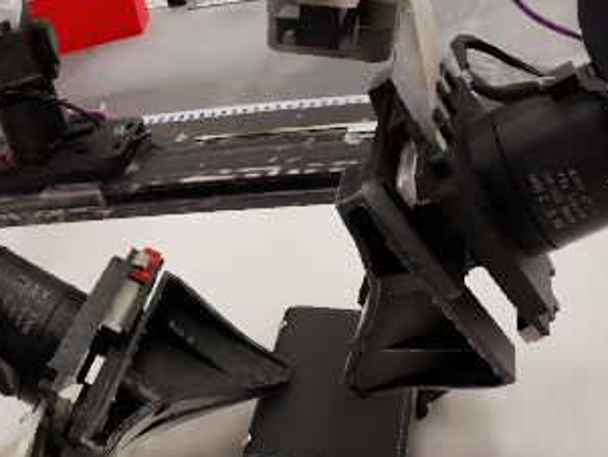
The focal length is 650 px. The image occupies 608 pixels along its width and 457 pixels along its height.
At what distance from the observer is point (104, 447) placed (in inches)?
8.99

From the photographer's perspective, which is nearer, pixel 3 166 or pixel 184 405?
pixel 184 405

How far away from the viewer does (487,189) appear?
205 millimetres

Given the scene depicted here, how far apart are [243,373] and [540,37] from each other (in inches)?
20.98

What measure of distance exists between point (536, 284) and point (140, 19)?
0.79m

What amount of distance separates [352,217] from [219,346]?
143mm

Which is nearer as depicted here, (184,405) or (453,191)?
(453,191)

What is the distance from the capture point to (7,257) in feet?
0.86

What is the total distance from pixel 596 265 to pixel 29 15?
485 millimetres

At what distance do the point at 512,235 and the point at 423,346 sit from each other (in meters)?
0.06

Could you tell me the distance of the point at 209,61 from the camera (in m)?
0.73

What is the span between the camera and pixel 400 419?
0.30 m

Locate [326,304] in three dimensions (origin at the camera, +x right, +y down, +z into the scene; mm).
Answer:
(13, 46, 389)

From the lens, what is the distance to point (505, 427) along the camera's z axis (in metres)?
0.30

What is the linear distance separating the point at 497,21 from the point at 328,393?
556 millimetres

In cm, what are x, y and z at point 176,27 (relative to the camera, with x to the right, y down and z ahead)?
(-18.2, -27.7, 86.4)

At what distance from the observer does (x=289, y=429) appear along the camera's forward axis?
0.981 feet

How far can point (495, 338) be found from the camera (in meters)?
0.23

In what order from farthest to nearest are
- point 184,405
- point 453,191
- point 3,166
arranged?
1. point 3,166
2. point 184,405
3. point 453,191

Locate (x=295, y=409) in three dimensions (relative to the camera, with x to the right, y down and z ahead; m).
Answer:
(-0.005, 0.088, 0.308)

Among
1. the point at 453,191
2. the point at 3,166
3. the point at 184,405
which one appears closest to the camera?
the point at 453,191

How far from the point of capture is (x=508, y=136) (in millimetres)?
203

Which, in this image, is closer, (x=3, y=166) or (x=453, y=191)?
(x=453, y=191)
